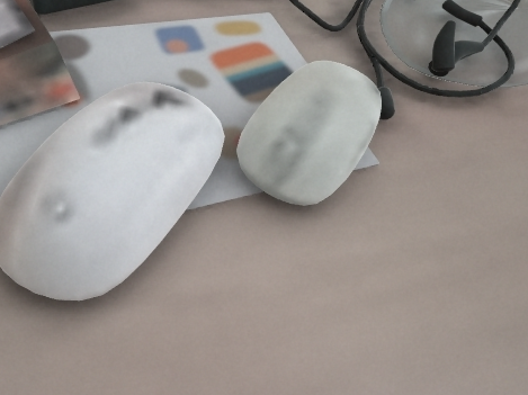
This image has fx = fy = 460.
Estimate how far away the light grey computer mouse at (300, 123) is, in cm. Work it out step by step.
Real size: about 5.6 cm
Endpoints: (265, 98), (357, 164)
Size in pixels = sqrt((357 - 265)^2 + (164 - 98)^2) = 113 px
Depth = focal length * real size / size in pixels = 460 * 5.6 / 113 = 22.8 cm
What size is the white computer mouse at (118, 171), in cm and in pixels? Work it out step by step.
Real size: about 11.2 cm
Endpoints: (20, 285), (187, 93)
Size in pixels = sqrt((187 - 20)^2 + (285 - 93)^2) = 254 px
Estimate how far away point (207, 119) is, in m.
0.222
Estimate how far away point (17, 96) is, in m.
0.240
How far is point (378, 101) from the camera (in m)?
0.247
